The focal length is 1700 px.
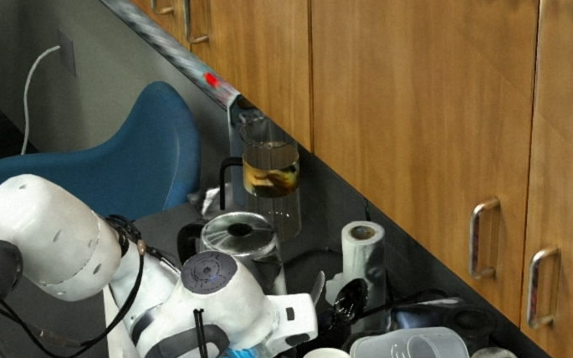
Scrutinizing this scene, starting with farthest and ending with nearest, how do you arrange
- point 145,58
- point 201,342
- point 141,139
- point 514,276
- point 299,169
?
point 145,58
point 141,139
point 299,169
point 201,342
point 514,276

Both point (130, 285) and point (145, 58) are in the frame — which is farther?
point (145, 58)

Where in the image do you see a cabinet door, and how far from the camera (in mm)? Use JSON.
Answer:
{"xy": [237, 27], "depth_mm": 2376}

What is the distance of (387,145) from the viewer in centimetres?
210.3

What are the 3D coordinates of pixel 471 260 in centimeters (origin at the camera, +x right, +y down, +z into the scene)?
(21.1, 9.3, 193.9)

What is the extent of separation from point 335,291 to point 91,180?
1176 mm

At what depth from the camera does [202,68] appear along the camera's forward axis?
362.3cm

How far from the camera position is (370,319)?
2717 mm

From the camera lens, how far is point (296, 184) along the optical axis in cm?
295.9

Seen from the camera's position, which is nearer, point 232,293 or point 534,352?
point 232,293

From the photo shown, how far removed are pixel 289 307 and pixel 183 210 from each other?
88.5cm

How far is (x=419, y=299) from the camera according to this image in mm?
2789

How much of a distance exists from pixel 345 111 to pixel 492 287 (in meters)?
0.330

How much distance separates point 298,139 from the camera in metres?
2.313

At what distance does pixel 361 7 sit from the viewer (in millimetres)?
2057

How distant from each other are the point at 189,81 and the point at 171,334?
5.613 feet

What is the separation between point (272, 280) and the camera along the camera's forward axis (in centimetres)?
259.1

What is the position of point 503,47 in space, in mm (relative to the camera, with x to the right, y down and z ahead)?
(232, -140, 1813)
